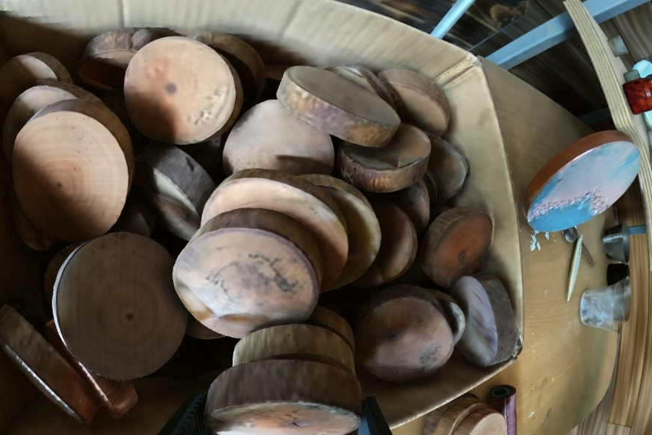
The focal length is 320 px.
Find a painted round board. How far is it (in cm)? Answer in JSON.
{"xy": [582, 197], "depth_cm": 28.7}
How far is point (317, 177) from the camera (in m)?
0.168
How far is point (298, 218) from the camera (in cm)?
14.9
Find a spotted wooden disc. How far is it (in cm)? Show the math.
Pixel: (256, 279)
Opposite edges: (175, 288), (321, 253)
Span in the image = sqrt((321 - 175)^2 + (288 - 253)^2) = 150 px
True span: about 7.4 cm
Depth = focal length * true span / span in the image = 320 * 7.4 / 150 = 15.8 cm
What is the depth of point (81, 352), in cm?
11.4
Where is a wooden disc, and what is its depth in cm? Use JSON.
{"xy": [256, 400], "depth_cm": 10.3}
